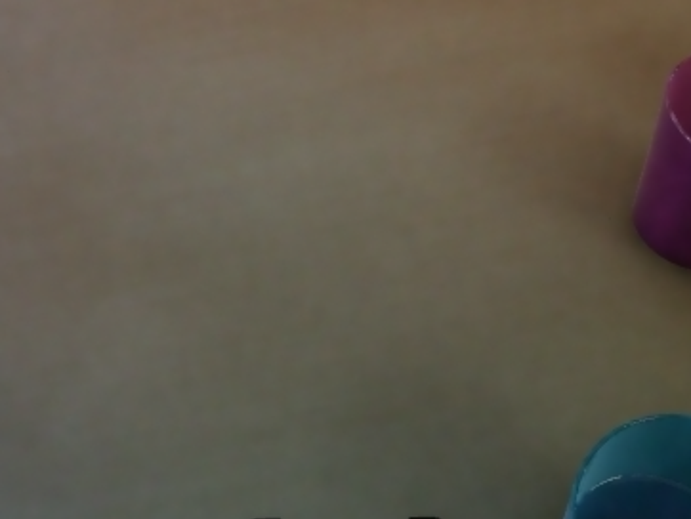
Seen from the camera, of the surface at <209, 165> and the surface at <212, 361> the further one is the surface at <209, 165>.
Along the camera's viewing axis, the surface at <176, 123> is 40.8 cm out.
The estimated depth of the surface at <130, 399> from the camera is 32.5 cm.
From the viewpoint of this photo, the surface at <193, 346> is 33.9 cm away.
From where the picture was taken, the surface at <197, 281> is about 35.6 cm away.
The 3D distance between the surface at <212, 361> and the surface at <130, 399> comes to 3.8 cm.
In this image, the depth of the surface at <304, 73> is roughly 43.0 cm.
